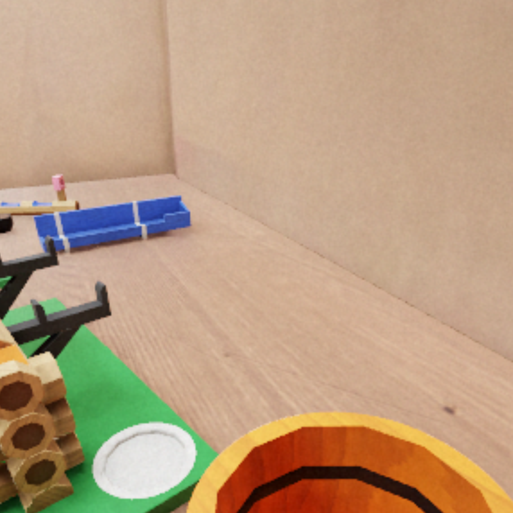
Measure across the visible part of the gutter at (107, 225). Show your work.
Actual span ≈ 18.5 cm
Edge pixels: (37, 236), (189, 214)
Apparent span = √((189 - 37)² + (236 - 214)²) = 154 px
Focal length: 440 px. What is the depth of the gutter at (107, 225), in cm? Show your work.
Depth = focal length · actual span / apparent span = 440 · 18.5 / 154 = 52.9 cm
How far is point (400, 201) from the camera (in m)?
0.368
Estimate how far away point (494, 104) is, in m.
0.279
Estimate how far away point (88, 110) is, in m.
0.856
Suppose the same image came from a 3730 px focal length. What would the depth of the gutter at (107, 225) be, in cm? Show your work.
Depth = focal length · actual span / apparent span = 3730 · 18.5 / 154 = 448.1 cm
